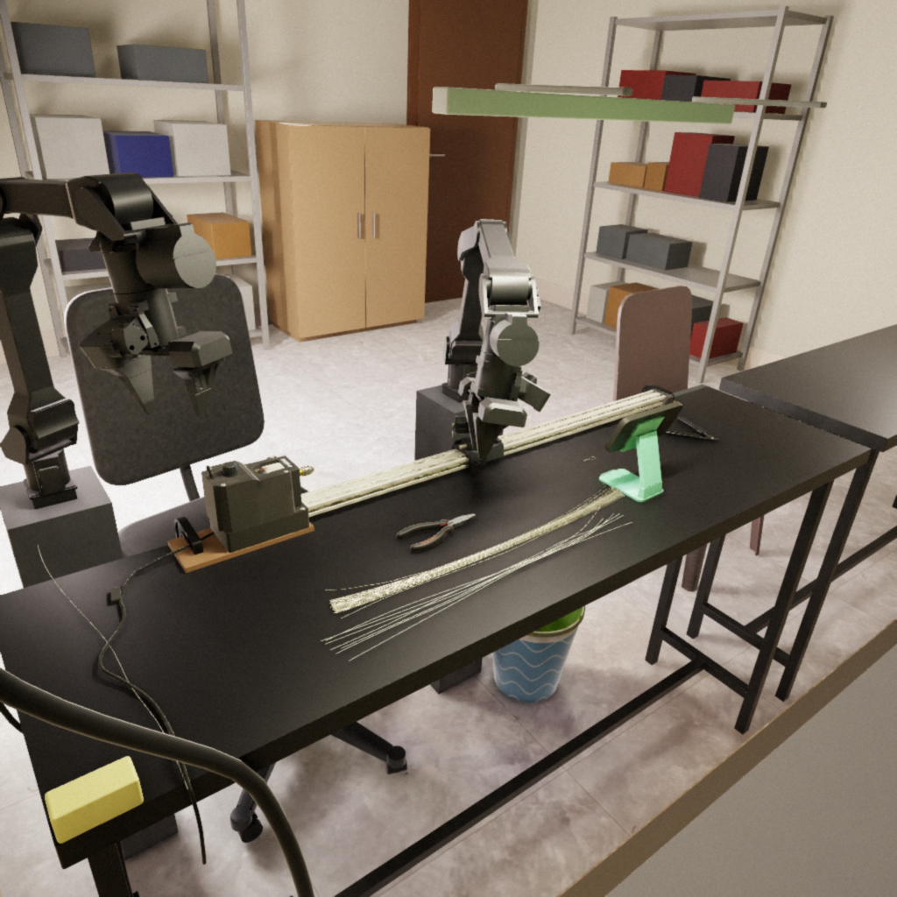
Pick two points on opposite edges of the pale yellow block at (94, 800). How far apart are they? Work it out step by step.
Actual span ≈ 4.4 cm
Endpoints: (83, 776), (104, 822)
Apparent span = √((104 − 83)² + (822 − 776)²) = 51 px
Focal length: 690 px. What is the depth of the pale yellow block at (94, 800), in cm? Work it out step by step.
Distance from the camera = focal length × actual span ÷ apparent span = 690 × 4.4 ÷ 51 = 59.5 cm
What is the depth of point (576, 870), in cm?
139.9
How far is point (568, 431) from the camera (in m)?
1.331
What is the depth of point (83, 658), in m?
0.778
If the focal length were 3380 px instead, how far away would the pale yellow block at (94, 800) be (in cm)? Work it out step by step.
Distance from the camera = focal length × actual span ÷ apparent span = 3380 × 4.4 ÷ 51 = 291.6 cm
